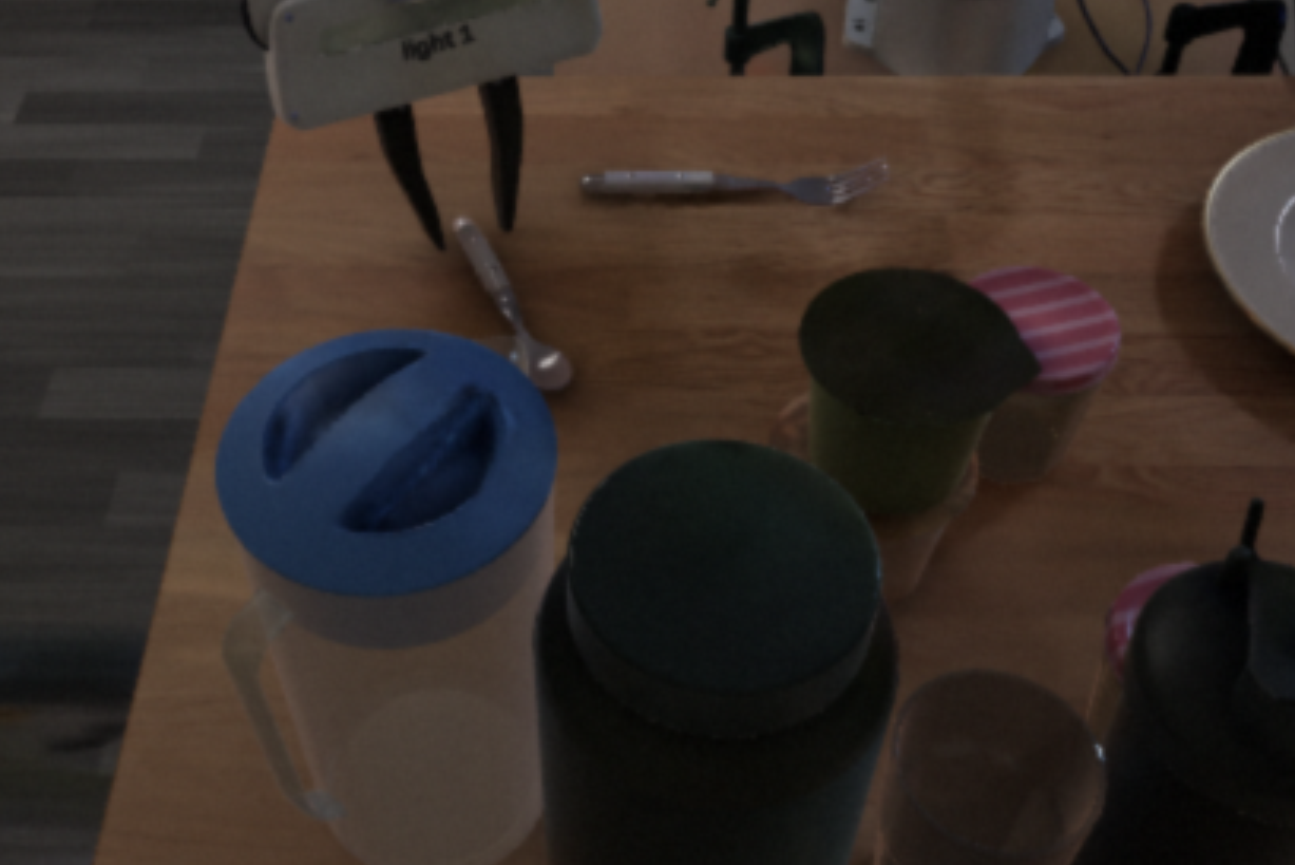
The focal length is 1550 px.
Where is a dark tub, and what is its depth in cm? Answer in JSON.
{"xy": [723, 841], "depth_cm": 53.9}
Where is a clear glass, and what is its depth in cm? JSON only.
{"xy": [1033, 784], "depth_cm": 62.7}
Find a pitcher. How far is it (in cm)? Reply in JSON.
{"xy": [419, 666], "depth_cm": 55.2}
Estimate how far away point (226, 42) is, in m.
2.713
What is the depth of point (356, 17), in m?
0.876
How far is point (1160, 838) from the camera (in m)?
0.559
